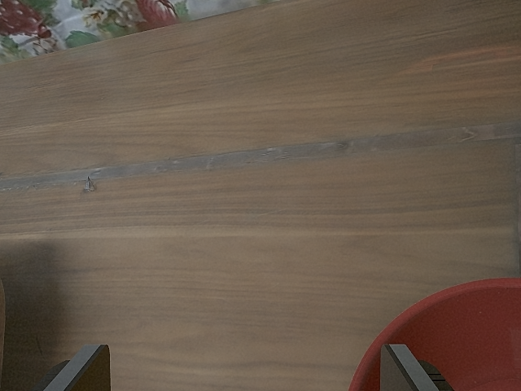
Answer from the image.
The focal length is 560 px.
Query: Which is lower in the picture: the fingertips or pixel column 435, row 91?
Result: The fingertips.
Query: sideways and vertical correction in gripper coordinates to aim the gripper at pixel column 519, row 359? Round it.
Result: 0.15 m right, then 0.05 m down.
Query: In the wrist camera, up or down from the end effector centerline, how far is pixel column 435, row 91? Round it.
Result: 0.12 m up.
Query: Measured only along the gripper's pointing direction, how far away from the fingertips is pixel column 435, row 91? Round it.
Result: 0.31 m.
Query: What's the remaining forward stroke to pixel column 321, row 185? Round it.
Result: 0.29 m.
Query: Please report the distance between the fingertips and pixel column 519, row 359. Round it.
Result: 0.20 m.
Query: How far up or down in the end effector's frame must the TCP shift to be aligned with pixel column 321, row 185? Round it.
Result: 0.04 m up.
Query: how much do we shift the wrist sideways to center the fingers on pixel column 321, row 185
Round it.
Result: 0.06 m right.
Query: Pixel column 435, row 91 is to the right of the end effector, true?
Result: Yes.
